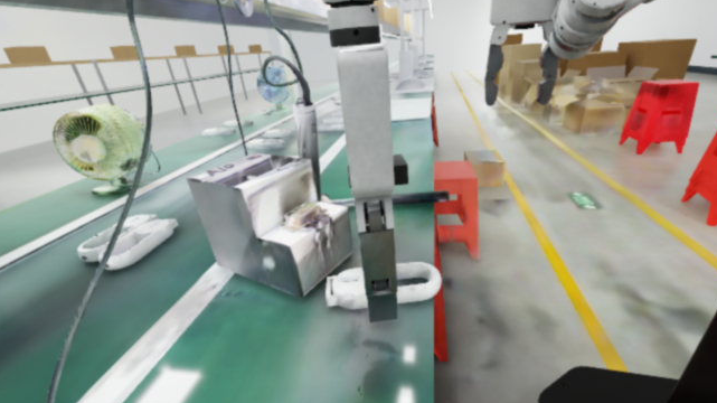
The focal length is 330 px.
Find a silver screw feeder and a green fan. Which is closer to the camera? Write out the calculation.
Silver screw feeder: at (242, 196), depth ~ 41.5 cm
Green fan: at (101, 148), depth ~ 83.1 cm
Depths: 41.5 < 83.1
Closer: silver screw feeder
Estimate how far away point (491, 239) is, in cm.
196.9
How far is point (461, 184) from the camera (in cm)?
163.2
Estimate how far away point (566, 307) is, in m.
1.434
